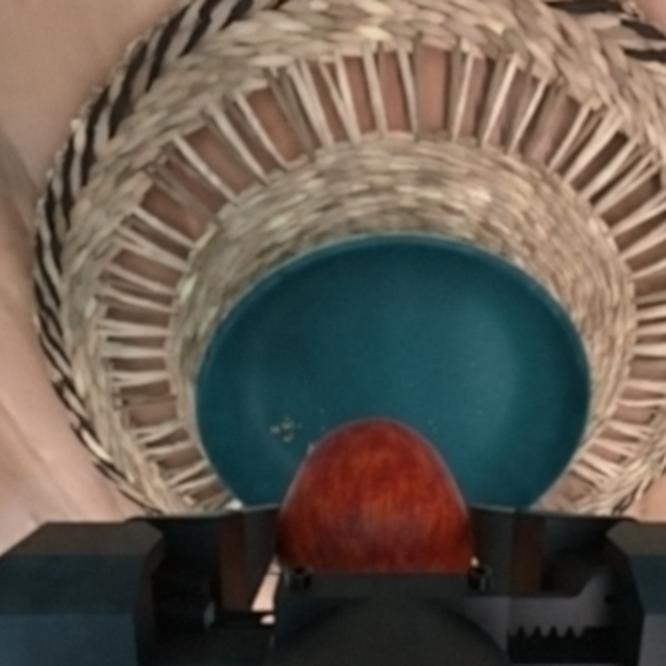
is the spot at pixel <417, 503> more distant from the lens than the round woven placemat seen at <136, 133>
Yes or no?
no
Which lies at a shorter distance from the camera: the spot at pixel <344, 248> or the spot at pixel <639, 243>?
the spot at pixel <344, 248>
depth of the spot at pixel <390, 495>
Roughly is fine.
6 inches
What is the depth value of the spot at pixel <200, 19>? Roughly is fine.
8 inches
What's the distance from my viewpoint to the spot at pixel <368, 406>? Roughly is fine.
11 inches
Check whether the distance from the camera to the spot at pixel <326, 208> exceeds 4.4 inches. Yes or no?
yes
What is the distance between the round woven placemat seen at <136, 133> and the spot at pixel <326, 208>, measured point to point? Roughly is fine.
3 inches
